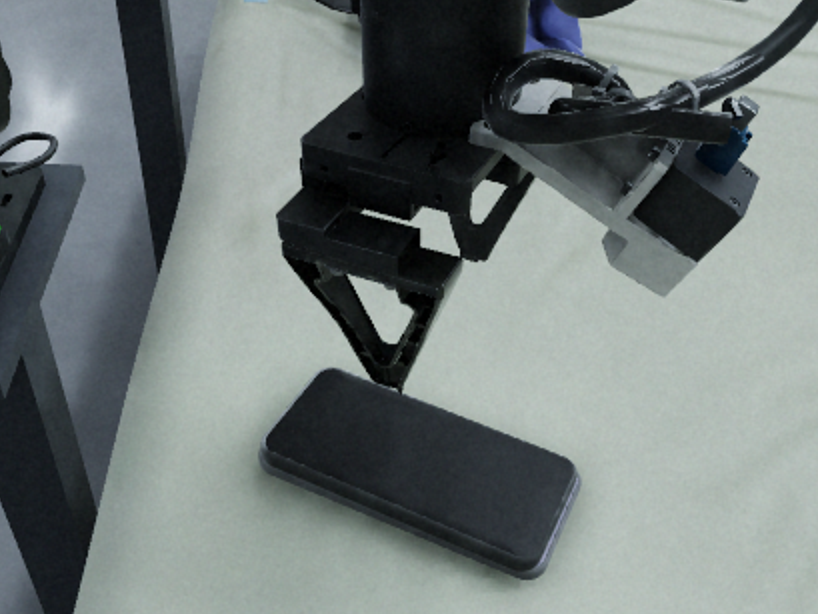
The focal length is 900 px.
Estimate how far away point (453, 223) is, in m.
0.421
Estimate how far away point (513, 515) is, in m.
0.447
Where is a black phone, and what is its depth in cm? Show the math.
Position in the image: (509, 475)
Opposite edges: (288, 405), (557, 521)
Size in pixels = √((557 − 288)² + (521 − 405)²) = 293 px
Actual size ≈ 15.6 cm
Depth = focal length × actual size ÷ size in pixels = 900 × 15.6 ÷ 293 = 47.9 cm
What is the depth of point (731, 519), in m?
0.481
